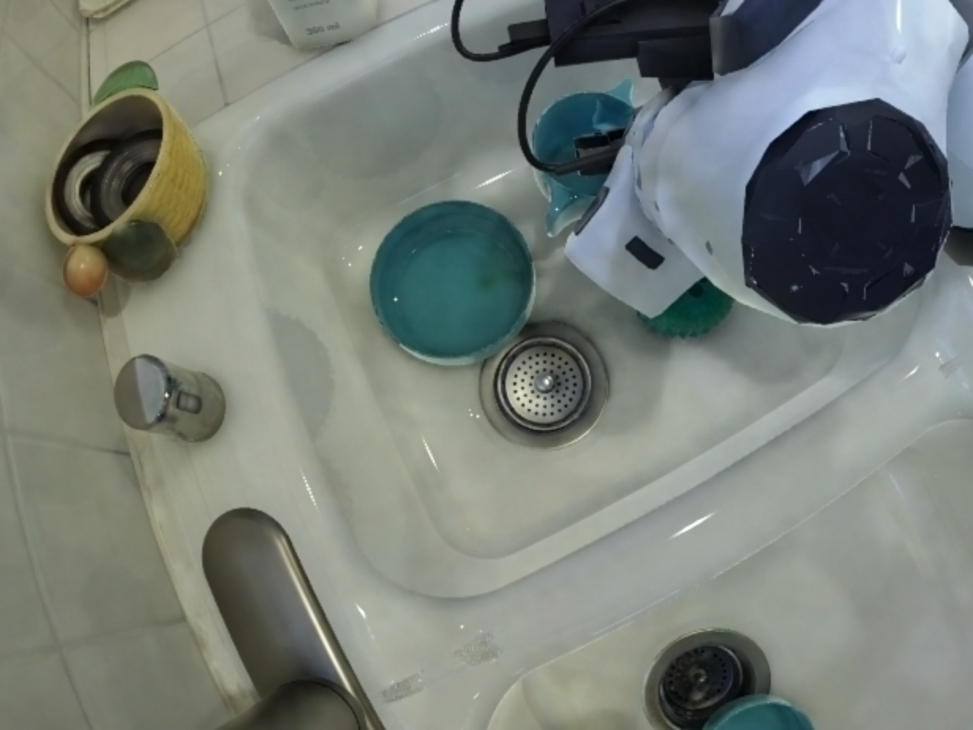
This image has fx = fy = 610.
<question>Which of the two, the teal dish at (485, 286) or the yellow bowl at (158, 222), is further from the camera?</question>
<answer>teal dish</answer>
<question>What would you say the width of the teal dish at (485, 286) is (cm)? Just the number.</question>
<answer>15.0</answer>
